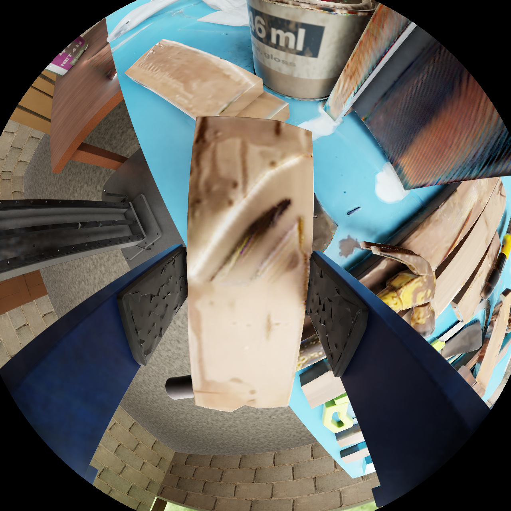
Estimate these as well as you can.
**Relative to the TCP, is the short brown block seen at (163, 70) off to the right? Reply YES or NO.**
NO

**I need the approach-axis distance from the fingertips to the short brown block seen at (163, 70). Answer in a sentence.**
The axial distance from the jaws to the short brown block seen at (163, 70) is 7.9 cm.

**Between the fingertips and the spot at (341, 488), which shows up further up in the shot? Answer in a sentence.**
In the shot, the fingertips appear further up.

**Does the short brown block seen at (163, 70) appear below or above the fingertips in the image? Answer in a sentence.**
In the image, the short brown block seen at (163, 70) is above the fingertips.

